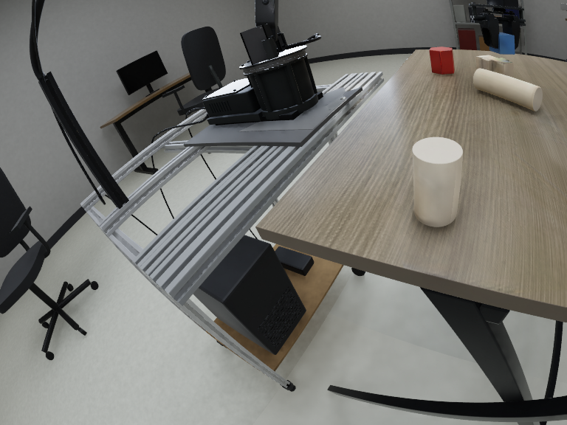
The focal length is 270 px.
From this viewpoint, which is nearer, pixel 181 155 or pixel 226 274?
pixel 181 155

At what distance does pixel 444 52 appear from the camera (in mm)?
315

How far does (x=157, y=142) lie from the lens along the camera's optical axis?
1.861 feet

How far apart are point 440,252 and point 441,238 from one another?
0.01 metres

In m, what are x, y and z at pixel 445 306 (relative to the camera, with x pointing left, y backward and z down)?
(-0.098, -0.134, 0.057)

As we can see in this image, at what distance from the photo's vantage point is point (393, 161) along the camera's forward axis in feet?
0.69

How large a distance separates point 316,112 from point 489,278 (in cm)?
29.3

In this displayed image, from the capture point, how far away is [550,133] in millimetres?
162

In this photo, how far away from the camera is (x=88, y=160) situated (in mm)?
291

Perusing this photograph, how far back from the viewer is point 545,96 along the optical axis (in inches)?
8.30

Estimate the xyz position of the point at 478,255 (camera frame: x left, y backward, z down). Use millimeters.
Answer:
(-109, -120, 24)

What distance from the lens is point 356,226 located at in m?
0.17

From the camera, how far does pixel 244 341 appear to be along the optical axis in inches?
28.14

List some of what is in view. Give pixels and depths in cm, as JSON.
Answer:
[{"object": "red hexagonal block", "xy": [447, 63], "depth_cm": 32.6}, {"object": "blue cube", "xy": [505, 47], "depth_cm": 23.1}, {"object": "upright cylinder", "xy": [433, 163], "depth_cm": 11.9}]

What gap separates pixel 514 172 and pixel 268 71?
29.7 centimetres

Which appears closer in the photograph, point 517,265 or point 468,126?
point 517,265

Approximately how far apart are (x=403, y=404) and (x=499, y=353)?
31.1 cm

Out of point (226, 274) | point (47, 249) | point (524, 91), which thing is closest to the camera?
point (524, 91)
